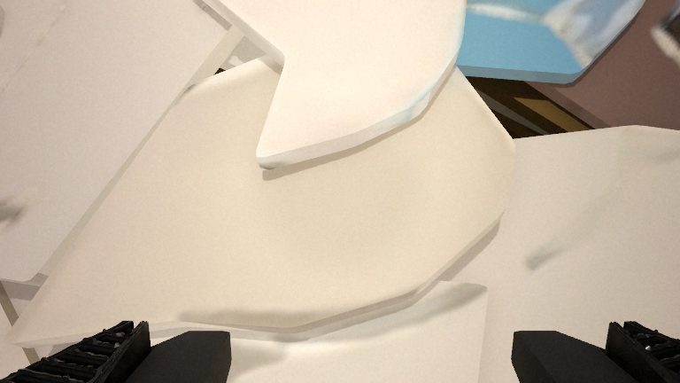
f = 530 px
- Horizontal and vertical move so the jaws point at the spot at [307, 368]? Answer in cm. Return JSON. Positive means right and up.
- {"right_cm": -2.0, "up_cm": -6.1}
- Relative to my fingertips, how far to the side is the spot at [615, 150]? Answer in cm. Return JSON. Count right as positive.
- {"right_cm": 11.6}
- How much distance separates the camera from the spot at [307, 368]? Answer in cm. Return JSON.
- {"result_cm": 20.9}
